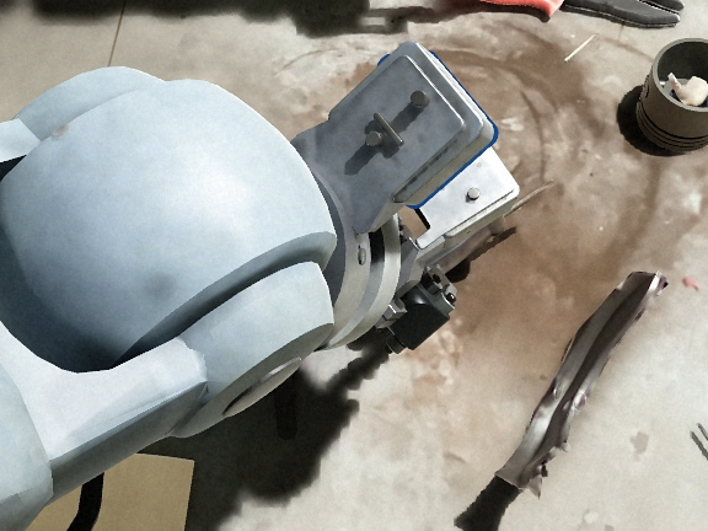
Question: Please tell me whether the cream scrap at pixel [697, 86] or the spot at [51, 489] is farther from the camera.
Answer: the cream scrap at pixel [697, 86]

Question: what depth is the spot at [128, 236] at
Give it in cm.
Answer: 20.8 cm

Question: What's the camera depth reading for the piston at pixel [660, 117] in cm?
Answer: 59.7 cm

Question: depth from camera for the spot at [113, 419]
Give it in cm.
Answer: 20.1 cm

Question: Compute the depth of the spot at [266, 346] in camera coordinates. Give it in cm.
Answer: 22.3 cm

Question: What's the camera depth reading for the spot at [263, 144] in cm?
Answer: 23.2 cm

Question: If you measured from the camera, would the spot at [446, 129] or the spot at [660, 97] be closer?
Answer: the spot at [446, 129]

